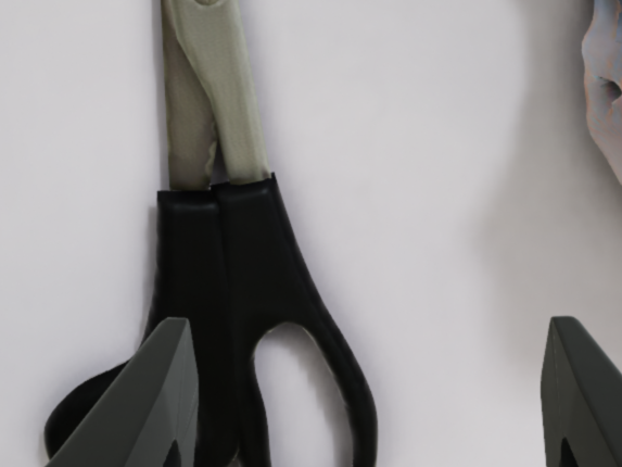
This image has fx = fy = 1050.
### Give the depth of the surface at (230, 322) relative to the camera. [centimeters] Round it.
Around 22 cm.

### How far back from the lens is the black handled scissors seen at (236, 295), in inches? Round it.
Around 9 in.

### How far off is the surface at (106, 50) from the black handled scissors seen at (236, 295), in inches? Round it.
Around 2 in.

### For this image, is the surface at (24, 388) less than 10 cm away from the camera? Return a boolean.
False

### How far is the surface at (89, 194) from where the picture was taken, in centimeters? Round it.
Around 22 cm.

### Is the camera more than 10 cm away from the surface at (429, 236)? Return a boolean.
True

